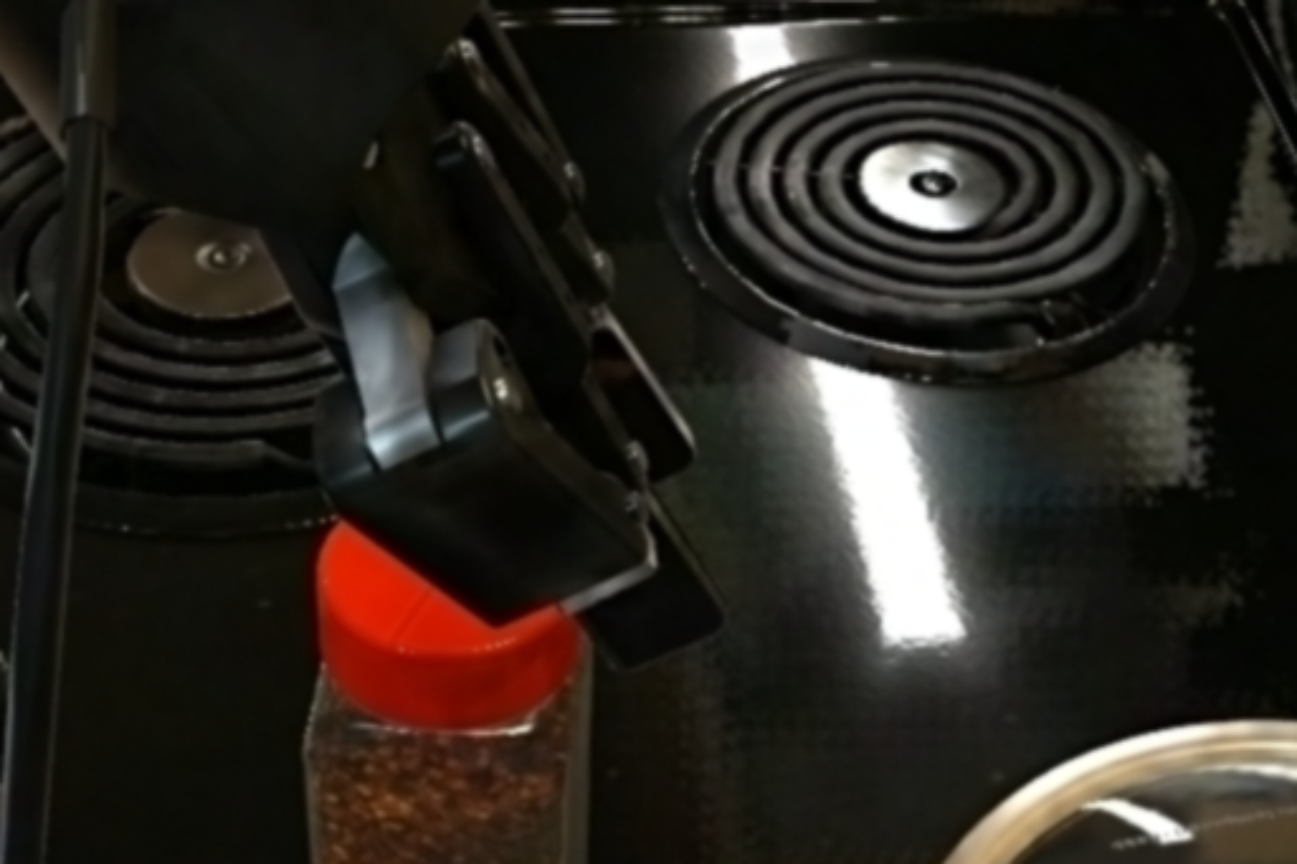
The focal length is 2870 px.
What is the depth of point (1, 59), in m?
0.39
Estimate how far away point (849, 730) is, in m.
0.79
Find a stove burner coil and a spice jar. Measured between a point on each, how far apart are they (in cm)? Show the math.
Stove burner coil: pixel (958, 239), depth ≈ 95.4 cm
Spice jar: pixel (490, 844), depth ≈ 62.8 cm
Gap across the image ≈ 19.1 cm
Depth gap = 95.4 - 62.8 = 32.6 cm
Straight-line distance = √(gap across the image² + depth gap²) = √(19.1² + 32.6²) = 37.8 cm
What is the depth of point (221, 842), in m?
0.74
